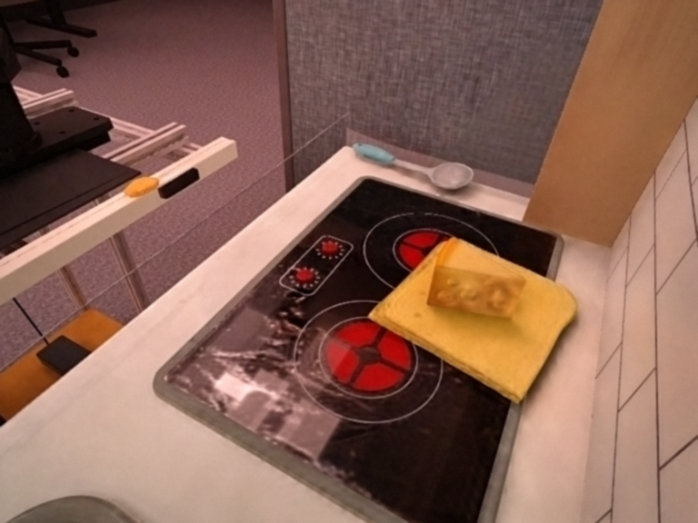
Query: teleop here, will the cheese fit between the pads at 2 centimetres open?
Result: nope
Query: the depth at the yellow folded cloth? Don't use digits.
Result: twenty-seven centimetres
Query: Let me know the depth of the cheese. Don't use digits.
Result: twenty-seven centimetres
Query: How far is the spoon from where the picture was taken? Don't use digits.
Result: forty-three centimetres
